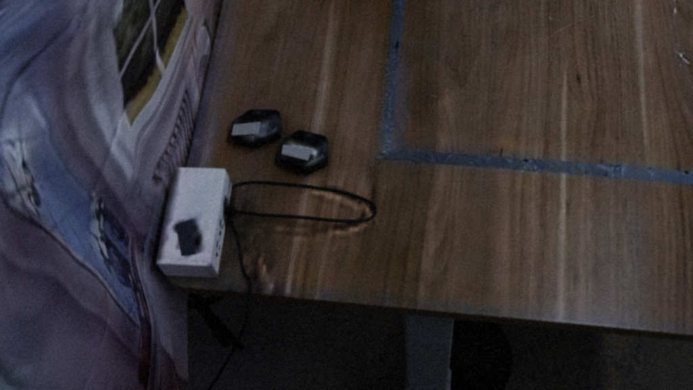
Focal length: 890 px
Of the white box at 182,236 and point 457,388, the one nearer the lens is the white box at 182,236.
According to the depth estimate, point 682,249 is 1.134 m from the camera.
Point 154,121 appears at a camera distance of 1.107 m.
